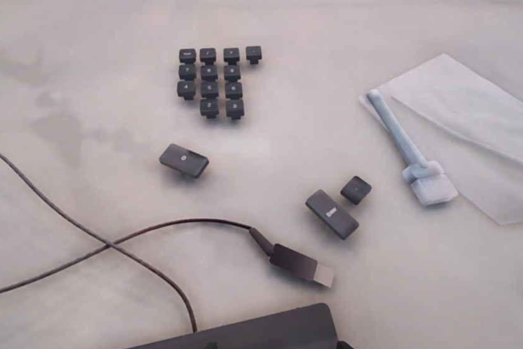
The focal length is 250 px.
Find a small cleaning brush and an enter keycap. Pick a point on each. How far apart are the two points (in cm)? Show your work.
Small cleaning brush: pixel (433, 191), depth ≈ 18.2 cm
Enter keycap: pixel (330, 213), depth ≈ 17.1 cm
Difference in the image plane ≈ 8.0 cm
Depth difference = 18.2 - 17.1 = 1.1 cm
Distance = sqrt(difference in the image plane^2 + depth difference^2) = sqrt(8.0^2 + 1.1^2) = 8.1 cm
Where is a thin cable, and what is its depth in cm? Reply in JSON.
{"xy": [194, 325], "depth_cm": 14.3}
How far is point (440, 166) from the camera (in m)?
0.192
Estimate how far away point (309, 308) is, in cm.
13.6
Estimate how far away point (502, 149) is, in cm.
19.4
